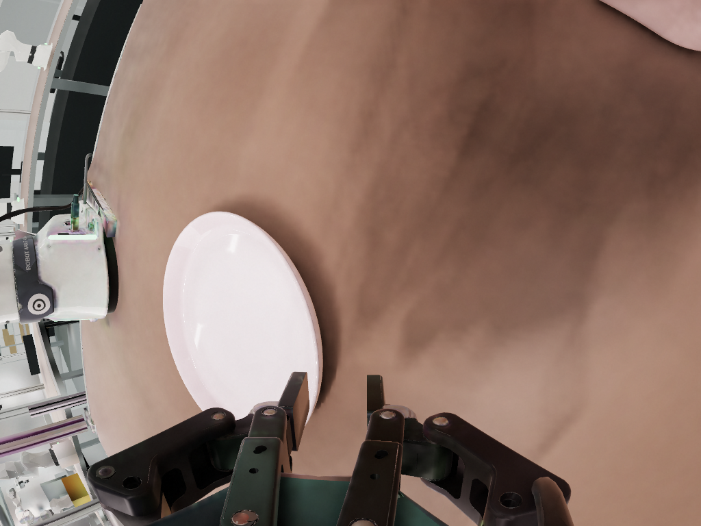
**What's the left-right, up-down, front-back correction to get the jaws on point <189, 405>?
A. right: 7.2 in, down: 4.4 in, forward: 6.1 in B. right: 7.2 in, up: 4.4 in, forward: 6.1 in C. left: 7.2 in, up: 4.4 in, forward: 6.1 in D. left: 7.2 in, down: 4.4 in, forward: 6.1 in**
D

**Up or down, going by the wrist camera, to point the end effector at point <371, 303>?
A. up B. down**
A

**Measured only along the gripper's pointing direction, how far away from the fingertips is point <328, 157>?
A. 3.4 in B. 2.2 in**
B

**I want to know how far point <371, 303> is from the camera.
A. 24.7 in B. 13.8 in C. 7.7 in**
C

**State the lateral offset of point <328, 157> with respect to the gripper tips. Measure in inches.**
Left: 0.4 in.

**Lateral shift needed to align the end effector with point <371, 303> in inches?**
Right: 0.6 in.

